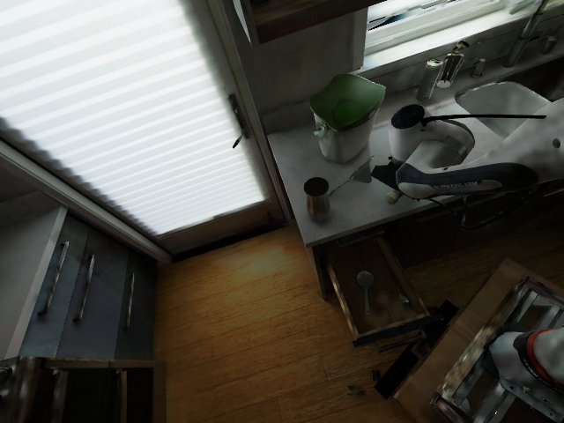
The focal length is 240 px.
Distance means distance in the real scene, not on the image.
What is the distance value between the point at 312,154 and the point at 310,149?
0.115 feet

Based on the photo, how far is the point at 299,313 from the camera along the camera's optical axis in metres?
1.546

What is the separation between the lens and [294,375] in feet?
4.484

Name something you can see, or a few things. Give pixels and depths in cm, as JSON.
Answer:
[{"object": "metal container", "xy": [319, 210], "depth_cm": 77.0}, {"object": "bin", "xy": [340, 109], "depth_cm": 81.7}, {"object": "open wooden drawer", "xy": [386, 300], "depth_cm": 94.1}]

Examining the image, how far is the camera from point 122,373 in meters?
1.105

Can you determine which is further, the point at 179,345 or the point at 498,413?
the point at 179,345

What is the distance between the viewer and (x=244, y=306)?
1.639 meters

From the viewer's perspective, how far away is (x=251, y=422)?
129.0 cm

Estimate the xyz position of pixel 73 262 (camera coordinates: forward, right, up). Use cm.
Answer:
(117.4, -103.7, -25.2)

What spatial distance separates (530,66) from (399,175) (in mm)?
1185

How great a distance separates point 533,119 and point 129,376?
1701 millimetres

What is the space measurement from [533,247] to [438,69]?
4.452 ft

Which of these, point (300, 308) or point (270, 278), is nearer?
point (300, 308)

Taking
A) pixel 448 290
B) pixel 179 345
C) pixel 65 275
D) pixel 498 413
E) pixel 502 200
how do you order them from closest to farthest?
pixel 498 413 < pixel 502 200 < pixel 65 275 < pixel 448 290 < pixel 179 345

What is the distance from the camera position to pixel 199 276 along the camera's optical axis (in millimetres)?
1831

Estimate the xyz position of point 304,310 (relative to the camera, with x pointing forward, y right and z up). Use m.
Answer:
(1.548, 0.147, -0.651)

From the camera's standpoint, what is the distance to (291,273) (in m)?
1.701

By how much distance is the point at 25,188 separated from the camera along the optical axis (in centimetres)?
110.7
